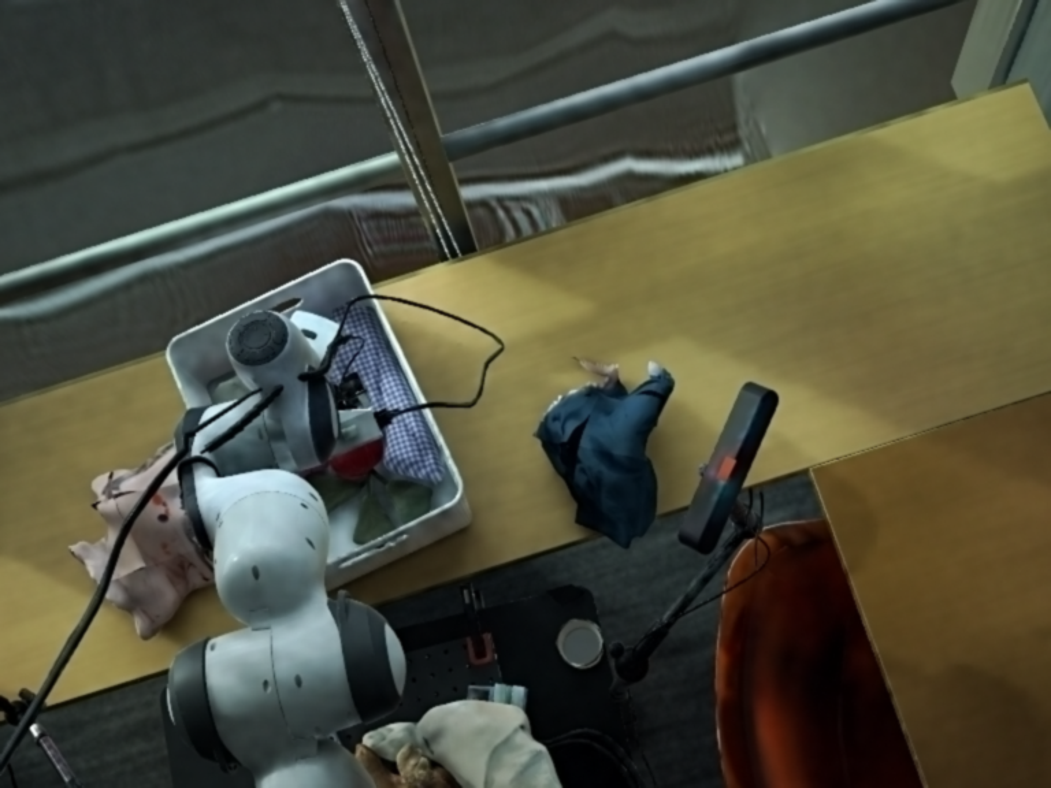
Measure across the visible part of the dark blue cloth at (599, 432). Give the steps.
Real span ≈ 22.3 cm
Opposite edges: (586, 527), (609, 366)
Apparent span = √((609 − 586)² + (527 − 366)²) = 163 px
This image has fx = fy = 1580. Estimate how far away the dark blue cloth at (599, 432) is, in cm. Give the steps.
Depth = focal length × real span ÷ apparent span = 1580 × 22.3 ÷ 163 = 216.2 cm
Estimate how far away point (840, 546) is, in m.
2.132
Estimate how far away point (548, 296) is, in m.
2.278
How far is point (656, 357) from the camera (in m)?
2.235
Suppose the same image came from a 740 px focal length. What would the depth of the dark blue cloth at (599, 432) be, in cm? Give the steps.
Depth = focal length × real span ÷ apparent span = 740 × 22.3 ÷ 163 = 101.2 cm
